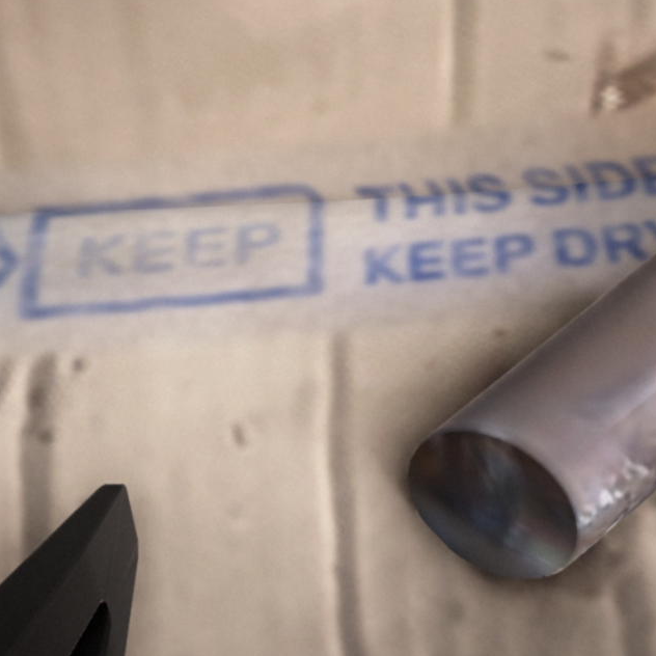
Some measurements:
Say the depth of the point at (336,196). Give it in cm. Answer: Roughly 14.7 cm from the viewpoint.
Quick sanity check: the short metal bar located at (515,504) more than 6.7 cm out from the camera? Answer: yes
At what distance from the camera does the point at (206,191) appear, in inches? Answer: It's roughly 5.8 in from the lens.
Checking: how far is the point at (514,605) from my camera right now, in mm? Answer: Maybe 126 mm.
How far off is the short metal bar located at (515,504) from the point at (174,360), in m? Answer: approx 0.064 m
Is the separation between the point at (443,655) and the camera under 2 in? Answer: no
